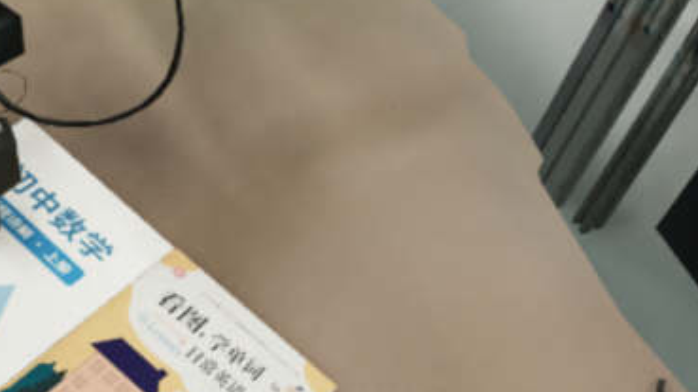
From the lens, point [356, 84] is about 1.48 m away.
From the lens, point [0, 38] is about 1.15 m away.
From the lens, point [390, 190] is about 1.42 m away.
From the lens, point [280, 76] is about 1.46 m away.
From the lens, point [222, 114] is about 1.42 m away.
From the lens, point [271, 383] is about 1.24 m away.
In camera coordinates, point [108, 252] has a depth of 1.27 m.
